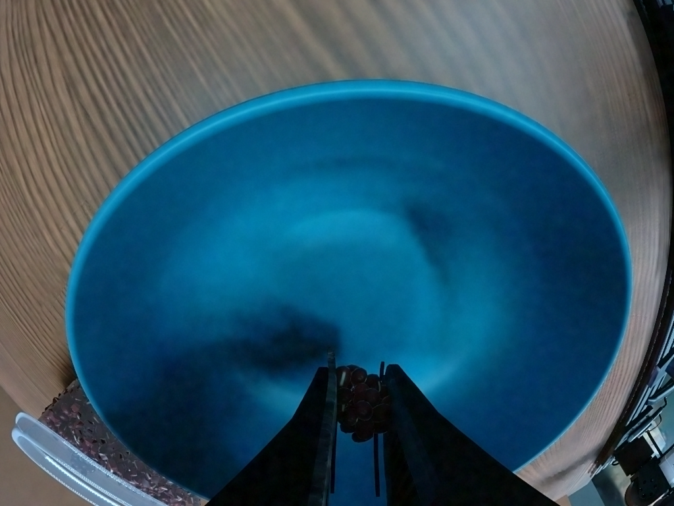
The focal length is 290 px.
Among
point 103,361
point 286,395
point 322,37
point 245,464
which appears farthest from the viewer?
point 286,395

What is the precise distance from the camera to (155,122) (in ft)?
0.293

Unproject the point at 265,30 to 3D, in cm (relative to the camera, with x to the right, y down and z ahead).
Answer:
(-2.5, -7.8, 7.9)

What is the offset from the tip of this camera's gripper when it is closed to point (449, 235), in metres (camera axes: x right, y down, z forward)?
(0.036, -0.053, 0.006)

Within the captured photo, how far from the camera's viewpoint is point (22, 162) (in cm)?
8.6

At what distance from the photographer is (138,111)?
0.284 feet

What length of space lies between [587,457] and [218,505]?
64.0 cm

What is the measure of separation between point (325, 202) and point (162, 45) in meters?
0.090

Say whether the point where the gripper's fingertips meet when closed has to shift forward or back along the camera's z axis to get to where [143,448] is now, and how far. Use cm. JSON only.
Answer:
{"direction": "back", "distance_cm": 2.9}

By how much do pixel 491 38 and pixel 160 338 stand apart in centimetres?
16.9

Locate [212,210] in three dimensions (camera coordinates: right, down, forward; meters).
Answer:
(-0.037, -0.013, 0.081)

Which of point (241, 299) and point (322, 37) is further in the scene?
point (241, 299)

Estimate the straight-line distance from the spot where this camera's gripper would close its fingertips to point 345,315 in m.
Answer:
0.028

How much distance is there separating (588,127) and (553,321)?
94 mm

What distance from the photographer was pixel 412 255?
0.111 meters

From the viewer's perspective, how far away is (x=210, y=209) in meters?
0.079

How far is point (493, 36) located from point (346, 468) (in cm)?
20.7

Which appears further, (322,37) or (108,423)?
(322,37)

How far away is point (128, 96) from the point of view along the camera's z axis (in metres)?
0.084

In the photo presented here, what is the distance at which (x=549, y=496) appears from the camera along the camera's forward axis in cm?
39.4

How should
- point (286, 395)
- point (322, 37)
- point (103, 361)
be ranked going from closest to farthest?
point (103, 361), point (322, 37), point (286, 395)

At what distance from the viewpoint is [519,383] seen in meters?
0.102

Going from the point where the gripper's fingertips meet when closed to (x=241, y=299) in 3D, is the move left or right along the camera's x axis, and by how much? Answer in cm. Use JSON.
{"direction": "left", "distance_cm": 4.8}

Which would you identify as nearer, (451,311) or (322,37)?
(322,37)

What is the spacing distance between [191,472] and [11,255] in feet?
0.593

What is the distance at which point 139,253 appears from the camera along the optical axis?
0.060 meters

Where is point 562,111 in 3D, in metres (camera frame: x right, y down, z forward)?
(0.099, -0.063, 0.091)
